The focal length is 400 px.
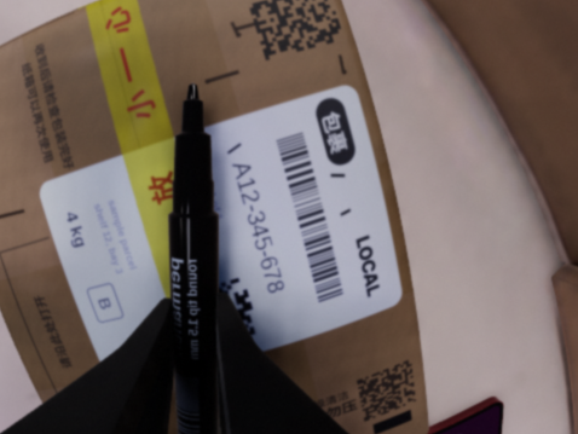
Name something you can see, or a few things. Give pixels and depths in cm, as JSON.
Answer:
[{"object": "black marker pen", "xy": [198, 236], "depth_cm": 10.4}]

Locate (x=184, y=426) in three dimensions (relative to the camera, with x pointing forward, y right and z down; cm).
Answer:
(11.3, -3.1, 6.7)

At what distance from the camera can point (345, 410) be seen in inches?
5.54

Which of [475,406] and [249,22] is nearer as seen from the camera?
[249,22]

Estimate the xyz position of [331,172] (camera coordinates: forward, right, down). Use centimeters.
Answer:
(12.7, 1.4, -1.4)

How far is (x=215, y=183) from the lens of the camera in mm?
121

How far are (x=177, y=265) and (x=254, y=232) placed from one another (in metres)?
0.029

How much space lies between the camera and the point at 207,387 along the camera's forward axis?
0.112m

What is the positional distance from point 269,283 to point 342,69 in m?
0.073

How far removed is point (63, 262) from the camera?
0.116m

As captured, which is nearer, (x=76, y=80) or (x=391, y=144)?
(x=76, y=80)

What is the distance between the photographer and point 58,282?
117 mm

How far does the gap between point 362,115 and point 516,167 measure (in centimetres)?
18.8

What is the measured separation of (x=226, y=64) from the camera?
4.56 inches

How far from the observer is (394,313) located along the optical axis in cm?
13.9

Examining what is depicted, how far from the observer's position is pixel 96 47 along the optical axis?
0.107 metres

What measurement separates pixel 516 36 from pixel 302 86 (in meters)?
0.142

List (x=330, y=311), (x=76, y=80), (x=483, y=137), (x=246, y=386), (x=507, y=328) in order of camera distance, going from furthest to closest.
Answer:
(x=507, y=328) > (x=483, y=137) > (x=330, y=311) > (x=76, y=80) > (x=246, y=386)
